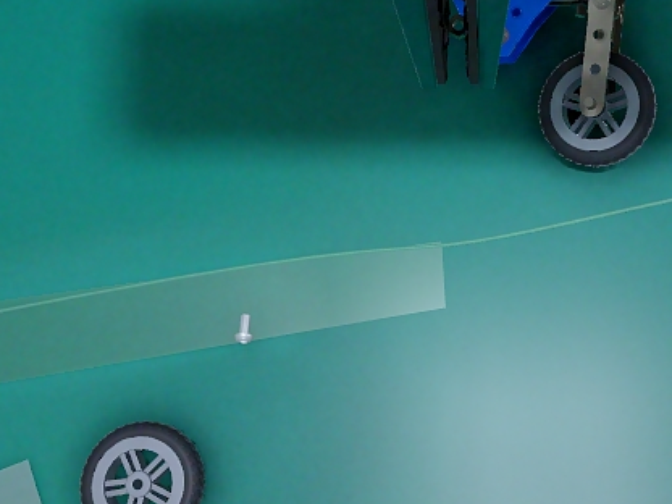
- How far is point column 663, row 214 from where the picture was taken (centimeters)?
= 28.2
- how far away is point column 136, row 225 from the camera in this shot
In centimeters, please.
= 30.7
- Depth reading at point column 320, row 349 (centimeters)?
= 29.1
